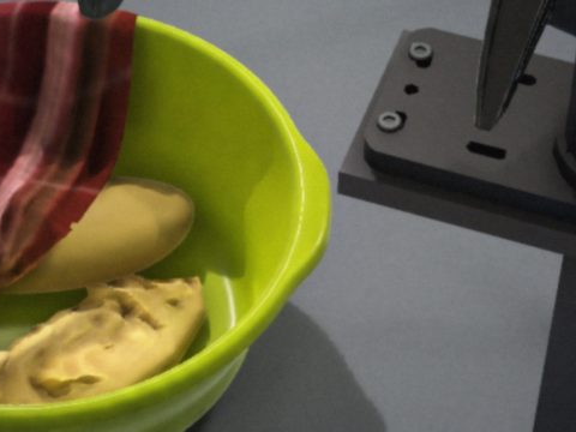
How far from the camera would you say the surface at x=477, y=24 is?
1.32 metres
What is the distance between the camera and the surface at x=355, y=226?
1.22 metres
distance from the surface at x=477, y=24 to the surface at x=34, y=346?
0.35 metres
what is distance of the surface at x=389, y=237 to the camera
1.22 metres
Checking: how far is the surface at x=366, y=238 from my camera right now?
1.22 metres
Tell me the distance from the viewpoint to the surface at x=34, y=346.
1.15 metres
